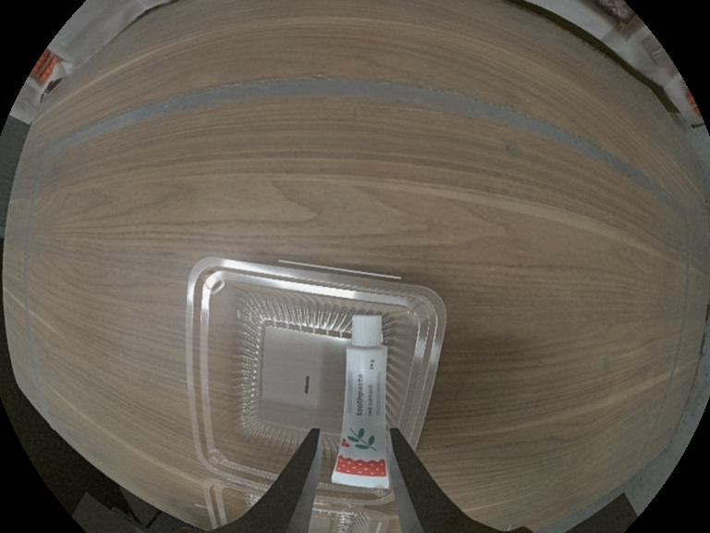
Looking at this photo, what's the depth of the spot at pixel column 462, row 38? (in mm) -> 164 millimeters
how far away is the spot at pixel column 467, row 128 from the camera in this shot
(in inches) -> 6.4 inches
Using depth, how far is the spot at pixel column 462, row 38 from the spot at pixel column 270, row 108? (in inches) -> 7.5 inches
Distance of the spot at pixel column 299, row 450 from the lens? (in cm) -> 8.8 centimeters
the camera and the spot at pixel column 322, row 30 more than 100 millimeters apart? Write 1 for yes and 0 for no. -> 1
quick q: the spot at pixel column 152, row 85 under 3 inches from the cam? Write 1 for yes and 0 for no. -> 0
